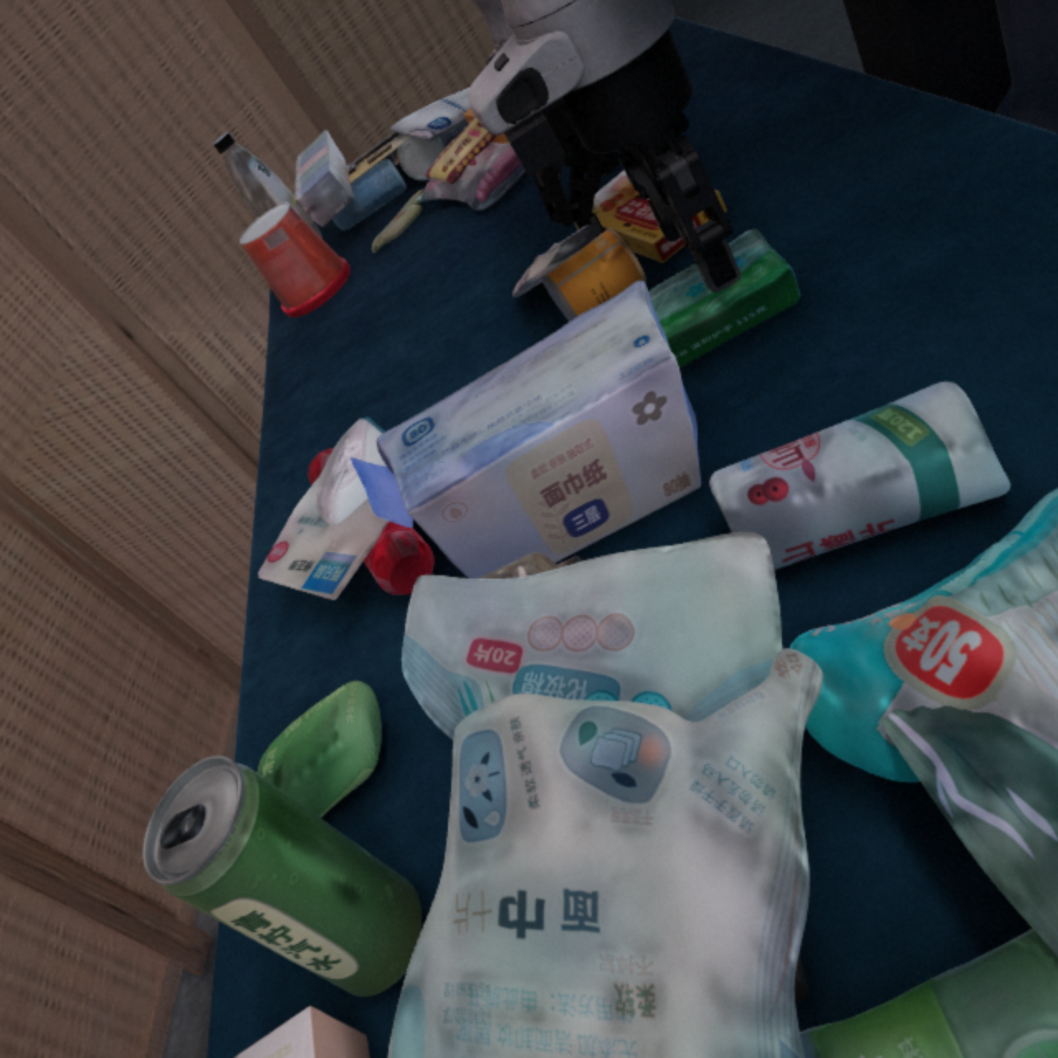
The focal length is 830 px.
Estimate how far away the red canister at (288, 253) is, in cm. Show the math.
Actual size ≈ 13.8 cm
Endpoints: (259, 217), (319, 292)
Size in the image = √((319 - 259)² + (292 - 217)²) = 96 px
Distance from the camera = focal length × actual size / size in the image = 830 × 13.8 / 96 = 119.3 cm
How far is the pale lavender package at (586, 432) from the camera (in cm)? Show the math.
Actual size ≈ 17.4 cm
Endpoints: (423, 529), (680, 377)
Size in the image = √((680 - 423)² + (529 - 377)²) = 299 px
Distance from the camera = focal length × actual size / size in the image = 830 × 17.4 / 299 = 48.3 cm
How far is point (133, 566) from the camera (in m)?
1.64
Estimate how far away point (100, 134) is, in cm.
173.8
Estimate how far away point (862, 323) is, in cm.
54.4
